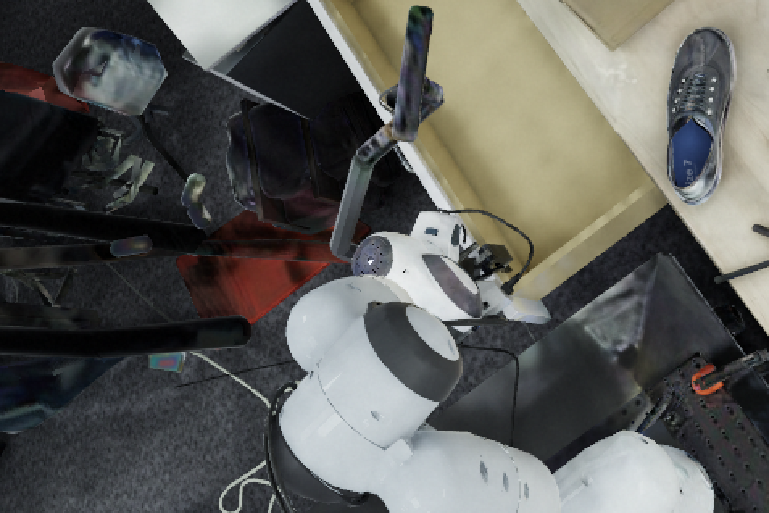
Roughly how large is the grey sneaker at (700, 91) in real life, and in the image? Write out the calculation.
Actual size ≈ 23.7 cm
Opposite edges: (683, 202), (711, 27)
Apparent size = sqrt((711 - 683)^2 + (202 - 27)^2) = 177 px
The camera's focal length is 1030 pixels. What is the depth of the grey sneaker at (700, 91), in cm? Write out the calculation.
Distance = focal length * actual size / apparent size = 1030 * 23.7 / 177 = 137.9 cm
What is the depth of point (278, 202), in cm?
259.2
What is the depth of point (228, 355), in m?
2.885
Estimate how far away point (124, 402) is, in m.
3.064
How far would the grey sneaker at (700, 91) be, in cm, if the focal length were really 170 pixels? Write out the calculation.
Distance = focal length * actual size / apparent size = 170 * 23.7 / 177 = 22.8 cm
